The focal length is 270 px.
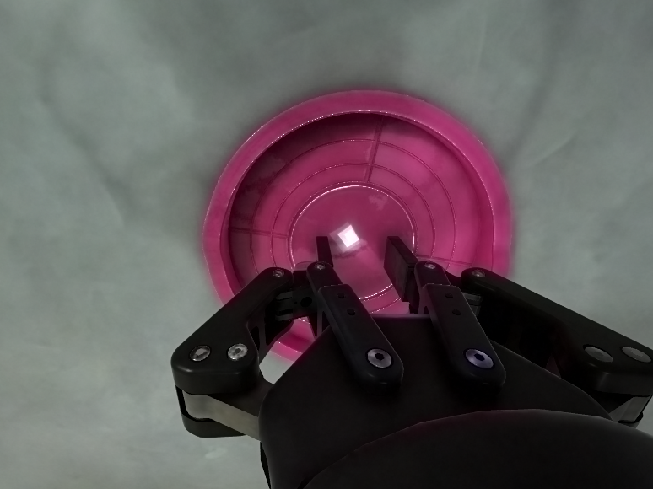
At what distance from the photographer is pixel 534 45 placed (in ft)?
0.47

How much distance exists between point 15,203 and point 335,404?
0.736 feet

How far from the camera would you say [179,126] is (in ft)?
0.47

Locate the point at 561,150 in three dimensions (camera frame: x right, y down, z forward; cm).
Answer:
(13.2, -5.4, 16.3)

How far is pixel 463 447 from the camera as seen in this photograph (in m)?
0.04

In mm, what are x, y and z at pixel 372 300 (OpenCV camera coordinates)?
(30, 37, 194)

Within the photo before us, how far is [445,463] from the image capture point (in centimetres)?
3.5

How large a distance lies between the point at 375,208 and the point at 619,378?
0.379 ft

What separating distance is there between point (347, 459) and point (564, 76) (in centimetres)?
20.0

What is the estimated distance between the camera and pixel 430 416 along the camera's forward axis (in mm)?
66

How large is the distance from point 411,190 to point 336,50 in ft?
0.28

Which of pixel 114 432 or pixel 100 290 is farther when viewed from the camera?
pixel 114 432

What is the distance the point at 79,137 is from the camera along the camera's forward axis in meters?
0.14

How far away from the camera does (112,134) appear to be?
0.472 ft

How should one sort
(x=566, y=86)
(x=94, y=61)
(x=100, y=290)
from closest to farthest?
(x=94, y=61)
(x=566, y=86)
(x=100, y=290)

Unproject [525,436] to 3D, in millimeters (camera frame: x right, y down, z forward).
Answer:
(23, 23, 36)

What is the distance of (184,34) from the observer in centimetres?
12.8

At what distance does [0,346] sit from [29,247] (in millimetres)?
96

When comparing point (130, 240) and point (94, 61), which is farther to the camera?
point (130, 240)

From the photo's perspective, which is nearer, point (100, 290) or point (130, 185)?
point (130, 185)

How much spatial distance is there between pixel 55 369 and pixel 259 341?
0.738 ft

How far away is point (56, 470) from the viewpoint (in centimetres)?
25.0

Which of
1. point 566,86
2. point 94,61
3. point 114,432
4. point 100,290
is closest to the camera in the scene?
point 94,61
